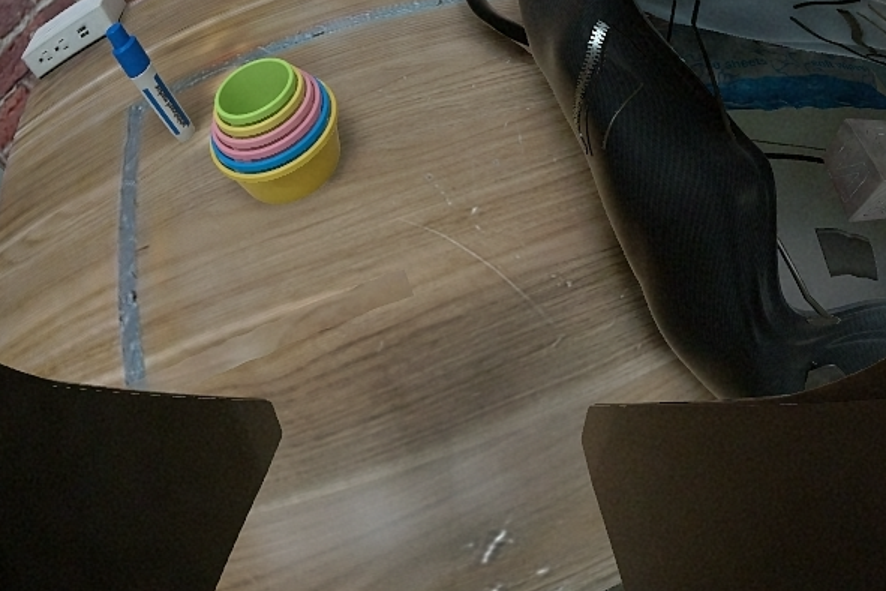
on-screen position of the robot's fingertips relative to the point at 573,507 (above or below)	above
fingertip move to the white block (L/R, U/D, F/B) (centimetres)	right: 27, then up: 5, then forward: 13
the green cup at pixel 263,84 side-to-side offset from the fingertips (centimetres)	left: 12
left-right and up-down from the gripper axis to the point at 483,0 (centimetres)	right: 2, then up: 14
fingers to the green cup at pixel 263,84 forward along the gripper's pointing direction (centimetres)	19
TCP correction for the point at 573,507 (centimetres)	right: 7, then down: 13
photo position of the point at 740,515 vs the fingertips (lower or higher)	lower
